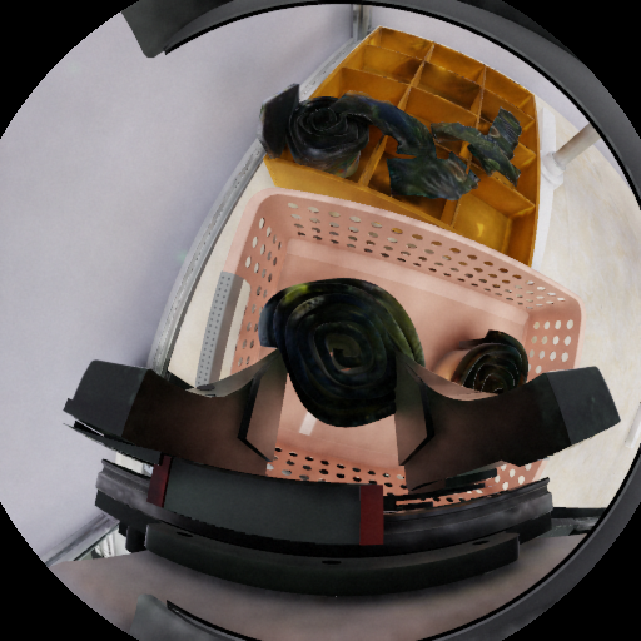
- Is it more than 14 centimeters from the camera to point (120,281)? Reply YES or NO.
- YES
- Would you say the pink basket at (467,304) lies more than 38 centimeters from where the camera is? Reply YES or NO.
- NO
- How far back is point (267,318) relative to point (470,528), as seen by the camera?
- 11.5 centimeters
